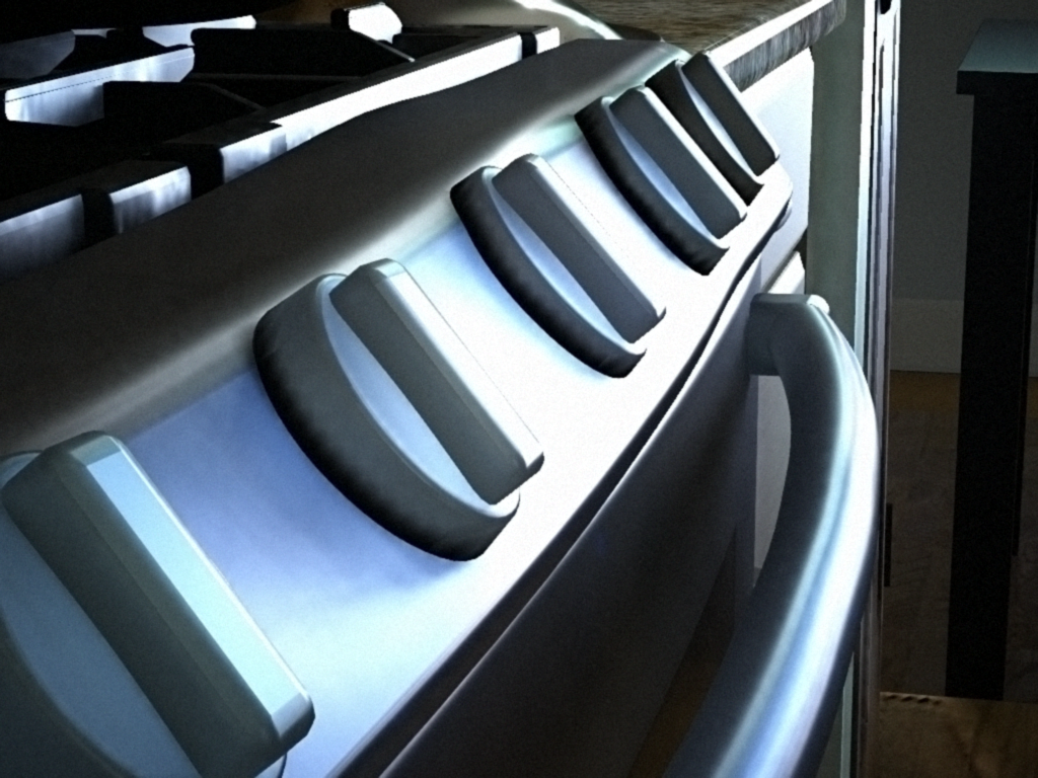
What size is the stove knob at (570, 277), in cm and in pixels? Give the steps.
Physical span ≈ 5.7 cm
Endpoints: (478, 169), (640, 359)
Apparent span = √((640 - 478)² + (359 - 169)²) = 250 px
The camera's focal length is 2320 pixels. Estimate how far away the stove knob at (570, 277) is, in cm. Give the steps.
Distance = focal length · physical span / apparent span = 2320 · 5.7 / 250 = 52.9 cm
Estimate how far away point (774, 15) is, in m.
1.310
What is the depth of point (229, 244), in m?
0.463
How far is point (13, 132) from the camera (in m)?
0.630
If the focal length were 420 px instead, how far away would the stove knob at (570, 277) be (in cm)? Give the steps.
Distance = focal length · physical span / apparent span = 420 · 5.7 / 250 = 9.6 cm
